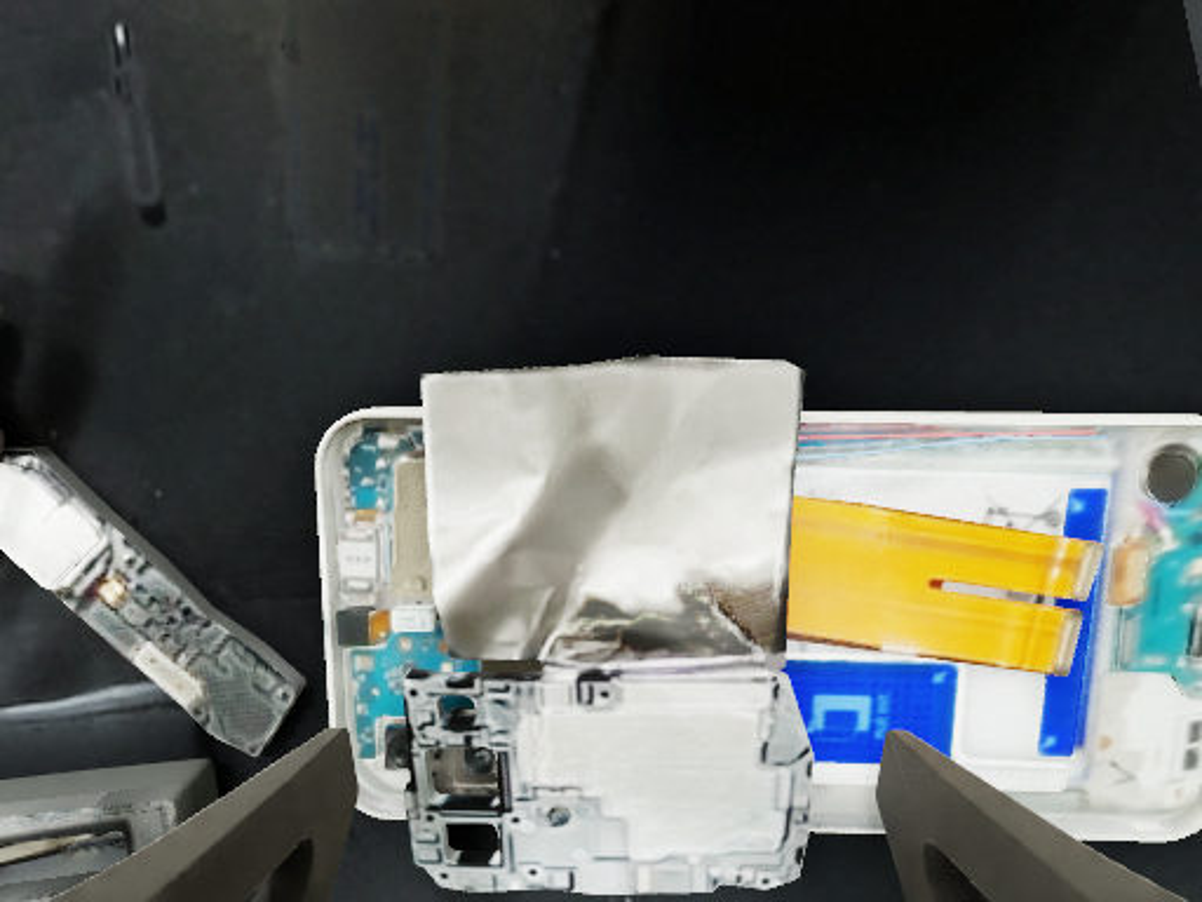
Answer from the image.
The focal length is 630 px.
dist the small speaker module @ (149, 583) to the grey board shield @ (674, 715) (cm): 10
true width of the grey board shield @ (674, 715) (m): 0.06
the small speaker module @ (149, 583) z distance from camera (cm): 12
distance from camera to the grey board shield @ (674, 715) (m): 0.11
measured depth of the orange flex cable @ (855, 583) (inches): 4
